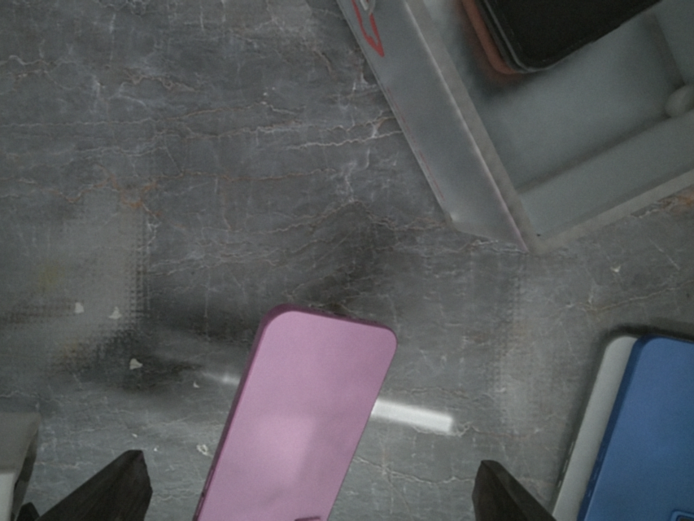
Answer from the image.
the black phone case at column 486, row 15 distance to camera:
20.9 cm
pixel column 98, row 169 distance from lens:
25.0 cm
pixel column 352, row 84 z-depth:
23.8 cm
